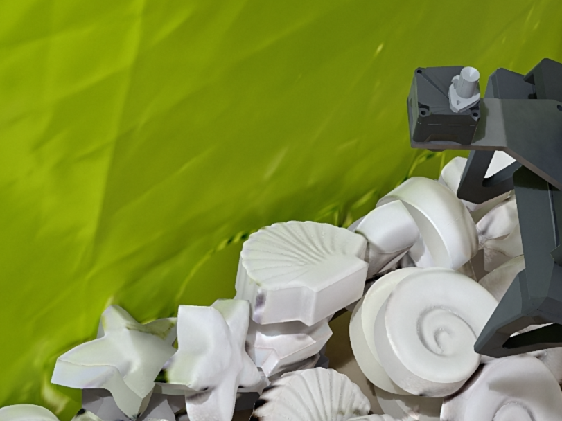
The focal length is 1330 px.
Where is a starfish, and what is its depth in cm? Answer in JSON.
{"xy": [120, 350], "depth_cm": 66.4}
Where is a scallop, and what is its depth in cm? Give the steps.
Position in the image: (325, 275)
Edge pixels: (237, 270), (366, 276)
Size in the image = √((366 − 237)² + (276 − 270)²) = 129 px
Real size ≈ 6.8 cm
Distance = focal length × real size ÷ size in the image = 1330 × 6.8 ÷ 129 = 70.1 cm
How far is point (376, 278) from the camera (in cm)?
74.9
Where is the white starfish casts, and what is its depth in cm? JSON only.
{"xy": [212, 356], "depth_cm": 63.3}
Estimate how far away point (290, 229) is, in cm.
70.7
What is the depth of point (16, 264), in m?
0.608
